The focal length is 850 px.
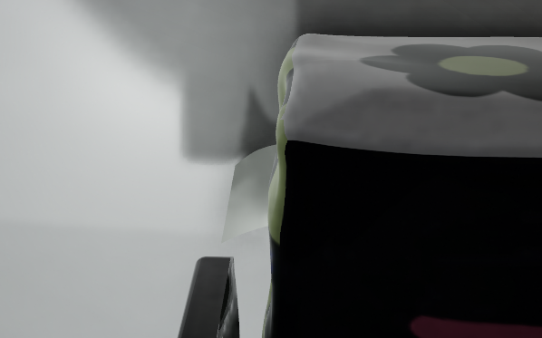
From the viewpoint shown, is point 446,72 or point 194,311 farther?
point 446,72

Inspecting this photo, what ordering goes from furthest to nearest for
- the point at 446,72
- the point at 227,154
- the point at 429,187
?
the point at 227,154 > the point at 446,72 > the point at 429,187

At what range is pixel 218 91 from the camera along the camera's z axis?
0.698ft

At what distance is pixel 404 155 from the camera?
13.3 centimetres

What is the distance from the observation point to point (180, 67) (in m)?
0.211

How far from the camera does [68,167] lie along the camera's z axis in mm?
220

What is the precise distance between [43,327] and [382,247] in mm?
132

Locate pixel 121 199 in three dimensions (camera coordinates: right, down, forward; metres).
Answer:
(-0.039, 0.008, 0.223)

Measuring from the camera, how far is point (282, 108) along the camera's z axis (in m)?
0.146

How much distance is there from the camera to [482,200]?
133 millimetres

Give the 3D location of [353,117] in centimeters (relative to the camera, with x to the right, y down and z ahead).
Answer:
(1.3, -0.8, 13.8)

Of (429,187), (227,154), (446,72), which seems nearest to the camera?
(429,187)

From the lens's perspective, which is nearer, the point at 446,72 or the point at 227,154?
the point at 446,72

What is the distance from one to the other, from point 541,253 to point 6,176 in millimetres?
141

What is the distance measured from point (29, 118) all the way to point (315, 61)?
86mm

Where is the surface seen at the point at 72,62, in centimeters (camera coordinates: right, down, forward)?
(-4.9, -2.6, 21.1)

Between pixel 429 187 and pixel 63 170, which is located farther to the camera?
pixel 63 170

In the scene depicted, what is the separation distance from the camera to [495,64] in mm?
167

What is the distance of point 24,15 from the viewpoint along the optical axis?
207mm

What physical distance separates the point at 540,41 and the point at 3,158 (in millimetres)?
136

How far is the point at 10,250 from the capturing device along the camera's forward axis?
228mm

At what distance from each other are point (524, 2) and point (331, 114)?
0.293 feet
